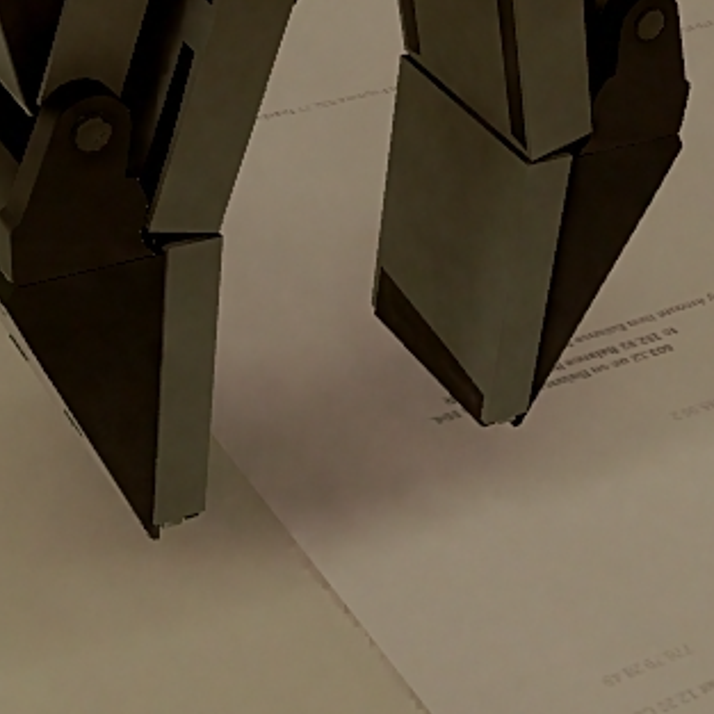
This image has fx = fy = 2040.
the spot at [199, 484] camera distance:
223 mm
nearer item, the spot at [226, 379] vs the spot at [35, 199]:
the spot at [35, 199]
less depth (the spot at [39, 172] vs the spot at [566, 249]):
the spot at [39, 172]
the spot at [258, 329] z distance from camera:
289 mm
depth of the spot at [539, 10]:
209 mm
